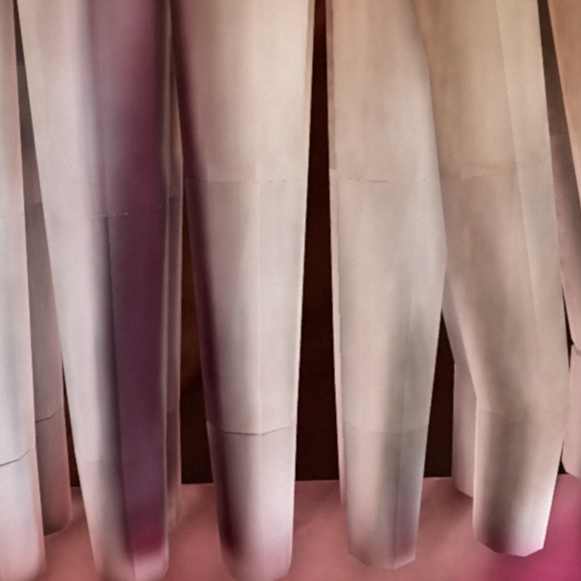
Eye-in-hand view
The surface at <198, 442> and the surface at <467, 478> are 0.060 m apart.
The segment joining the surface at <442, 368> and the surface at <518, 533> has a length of 0.066 m.
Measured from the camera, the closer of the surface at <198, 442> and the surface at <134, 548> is the surface at <134, 548>.
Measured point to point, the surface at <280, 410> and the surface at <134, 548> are 0.016 m apart.
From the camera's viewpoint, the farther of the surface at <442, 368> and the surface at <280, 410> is the surface at <442, 368>.
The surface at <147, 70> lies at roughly 0.055 m from the camera.
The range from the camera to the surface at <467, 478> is 0.072 m.
